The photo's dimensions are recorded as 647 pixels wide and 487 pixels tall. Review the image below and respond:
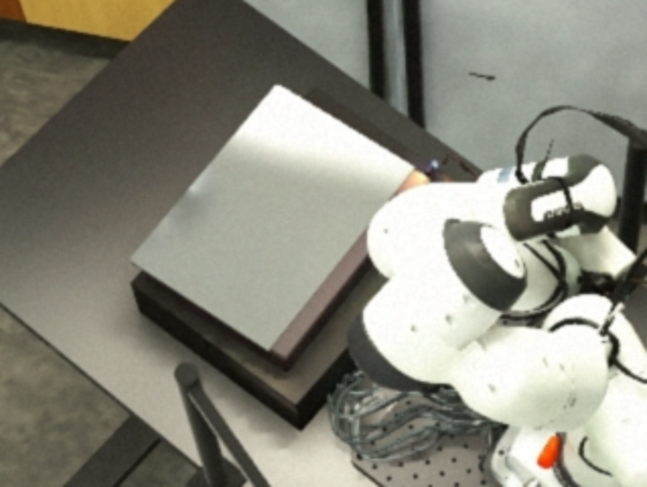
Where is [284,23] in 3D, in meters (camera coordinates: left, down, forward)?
(0.065, -0.371, 3.660)

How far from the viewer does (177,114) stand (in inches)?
126.59

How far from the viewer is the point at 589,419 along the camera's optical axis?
242.3cm

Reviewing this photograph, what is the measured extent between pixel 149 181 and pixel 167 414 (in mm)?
374

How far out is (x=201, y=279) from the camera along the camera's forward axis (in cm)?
292.8

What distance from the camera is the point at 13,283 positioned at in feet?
10.18

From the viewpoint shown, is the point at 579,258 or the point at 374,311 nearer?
the point at 374,311

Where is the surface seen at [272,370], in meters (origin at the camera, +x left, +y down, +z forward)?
(0.068, 0.170, 2.908)

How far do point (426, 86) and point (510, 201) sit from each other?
4.147ft

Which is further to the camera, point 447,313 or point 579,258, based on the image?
point 579,258

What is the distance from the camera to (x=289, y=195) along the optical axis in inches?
117.32

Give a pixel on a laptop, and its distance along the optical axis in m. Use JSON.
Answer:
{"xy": [252, 203], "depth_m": 2.977}

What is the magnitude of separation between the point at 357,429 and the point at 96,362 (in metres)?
0.39

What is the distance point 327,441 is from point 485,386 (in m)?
0.68

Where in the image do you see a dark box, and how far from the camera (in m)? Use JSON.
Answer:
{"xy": [317, 364], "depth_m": 2.908}

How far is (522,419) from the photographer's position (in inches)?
92.30

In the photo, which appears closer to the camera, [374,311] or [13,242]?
[374,311]

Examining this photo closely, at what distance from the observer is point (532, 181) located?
2637mm

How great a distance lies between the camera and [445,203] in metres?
2.40
